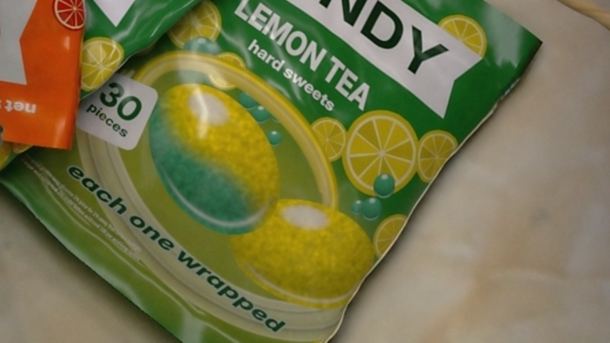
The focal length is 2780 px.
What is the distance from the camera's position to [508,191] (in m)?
0.917

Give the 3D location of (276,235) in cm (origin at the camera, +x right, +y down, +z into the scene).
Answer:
(-0.9, 2.0, 88.7)

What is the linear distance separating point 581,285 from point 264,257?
0.109 m

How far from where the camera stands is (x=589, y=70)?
0.922 meters

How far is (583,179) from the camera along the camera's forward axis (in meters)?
0.919

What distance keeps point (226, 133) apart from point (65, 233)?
0.061 metres

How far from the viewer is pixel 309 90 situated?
88.5 cm

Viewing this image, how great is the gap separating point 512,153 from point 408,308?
2.44 inches

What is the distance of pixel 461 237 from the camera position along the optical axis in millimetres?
915

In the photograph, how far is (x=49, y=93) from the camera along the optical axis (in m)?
0.870

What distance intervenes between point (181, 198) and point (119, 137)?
28mm

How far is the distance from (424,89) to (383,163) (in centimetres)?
2.9

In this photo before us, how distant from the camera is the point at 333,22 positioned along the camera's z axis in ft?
2.936

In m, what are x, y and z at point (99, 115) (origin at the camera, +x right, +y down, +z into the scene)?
(-0.066, -0.018, 0.889)

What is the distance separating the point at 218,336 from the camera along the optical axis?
891 mm

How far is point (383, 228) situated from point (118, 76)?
0.098 meters

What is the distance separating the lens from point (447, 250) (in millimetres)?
914

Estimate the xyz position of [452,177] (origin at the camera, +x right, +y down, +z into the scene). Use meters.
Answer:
(0.049, 0.002, 0.916)
